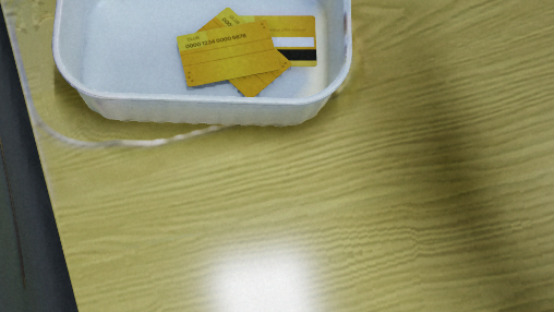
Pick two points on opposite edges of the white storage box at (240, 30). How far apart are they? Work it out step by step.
Actual size ~ 25.6 cm
Endpoints: (53, 30), (351, 30)
Size in pixels = 351 - 53 = 298 px
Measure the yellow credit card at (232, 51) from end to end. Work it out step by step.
Actual size ~ 8.6 cm
Endpoints: (182, 61), (273, 44)
Size in pixels = sqrt((273 - 182)**2 + (61 - 44)**2) = 93 px
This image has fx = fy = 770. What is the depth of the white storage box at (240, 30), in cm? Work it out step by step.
Distance from the camera = focal length * actual size / size in pixels = 770 * 25.6 / 298 = 66.1 cm
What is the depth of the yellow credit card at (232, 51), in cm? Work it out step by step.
Distance from the camera = focal length * actual size / size in pixels = 770 * 8.6 / 93 = 71.2 cm
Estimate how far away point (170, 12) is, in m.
0.734
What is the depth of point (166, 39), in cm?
72.4
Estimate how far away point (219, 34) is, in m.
0.718
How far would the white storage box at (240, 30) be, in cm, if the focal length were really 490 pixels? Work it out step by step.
Distance from the camera = focal length * actual size / size in pixels = 490 * 25.6 / 298 = 42.1 cm
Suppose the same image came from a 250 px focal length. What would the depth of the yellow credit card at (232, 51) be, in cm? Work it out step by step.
Distance from the camera = focal length * actual size / size in pixels = 250 * 8.6 / 93 = 23.1 cm
